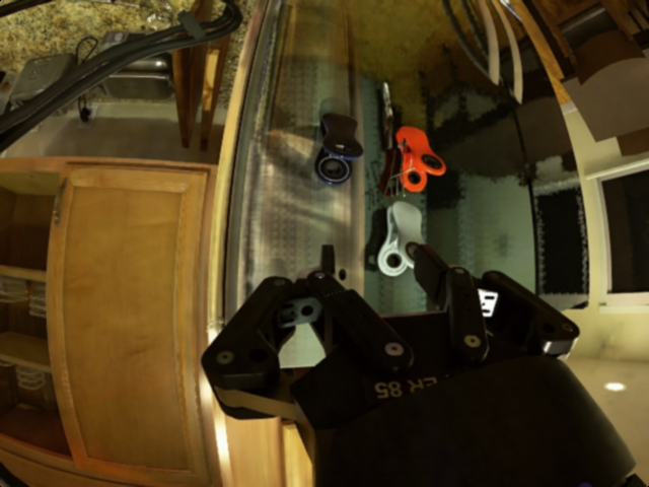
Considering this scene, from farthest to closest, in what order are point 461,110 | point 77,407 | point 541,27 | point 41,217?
point 541,27 → point 41,217 → point 77,407 → point 461,110

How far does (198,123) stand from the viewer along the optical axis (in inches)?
37.17

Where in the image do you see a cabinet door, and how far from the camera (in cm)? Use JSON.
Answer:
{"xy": [121, 242], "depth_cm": 54.5}

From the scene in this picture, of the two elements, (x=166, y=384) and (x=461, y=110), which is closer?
(x=461, y=110)

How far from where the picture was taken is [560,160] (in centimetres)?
48.9

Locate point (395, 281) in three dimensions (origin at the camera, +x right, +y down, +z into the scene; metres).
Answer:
(0.068, 0.036, 0.258)

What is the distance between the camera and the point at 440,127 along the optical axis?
12.11 inches

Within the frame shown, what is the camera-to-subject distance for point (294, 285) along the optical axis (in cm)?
12.5

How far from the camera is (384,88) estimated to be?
0.270 m

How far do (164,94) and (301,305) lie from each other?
1.031m

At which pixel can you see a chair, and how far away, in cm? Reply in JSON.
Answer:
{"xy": [583, 67], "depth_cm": 67.6}

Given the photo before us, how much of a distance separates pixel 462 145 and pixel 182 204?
600mm

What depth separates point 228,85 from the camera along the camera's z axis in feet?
3.182

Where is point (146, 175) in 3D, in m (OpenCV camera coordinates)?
(-0.436, -0.168, 0.574)

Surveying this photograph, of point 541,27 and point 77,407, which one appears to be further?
point 541,27

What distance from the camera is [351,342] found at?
87mm

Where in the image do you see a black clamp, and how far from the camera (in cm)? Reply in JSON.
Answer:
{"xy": [334, 145], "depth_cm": 20.7}

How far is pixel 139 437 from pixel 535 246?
38.69 inches

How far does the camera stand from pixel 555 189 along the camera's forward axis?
0.443 meters

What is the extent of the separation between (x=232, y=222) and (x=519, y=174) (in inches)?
17.19
